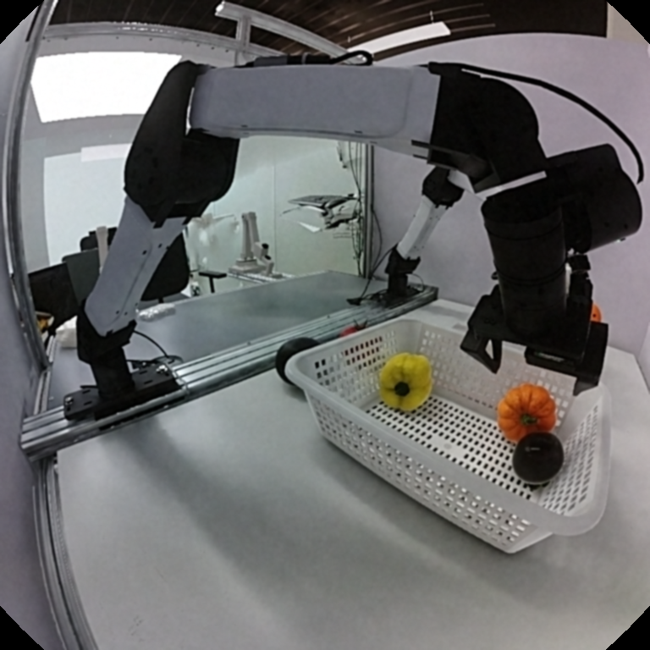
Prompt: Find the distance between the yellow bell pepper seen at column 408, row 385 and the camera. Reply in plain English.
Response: The distance from the camera to the yellow bell pepper seen at column 408, row 385 is 38.5 centimetres.

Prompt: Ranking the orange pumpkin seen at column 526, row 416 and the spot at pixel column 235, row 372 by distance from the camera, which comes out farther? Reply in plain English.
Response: Between the spot at pixel column 235, row 372 and the orange pumpkin seen at column 526, row 416, the one that lies farther from the camera is the spot at pixel column 235, row 372.

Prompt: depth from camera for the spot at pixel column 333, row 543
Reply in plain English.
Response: From where the picture was taken, the spot at pixel column 333, row 543 is about 21.8 centimetres away.

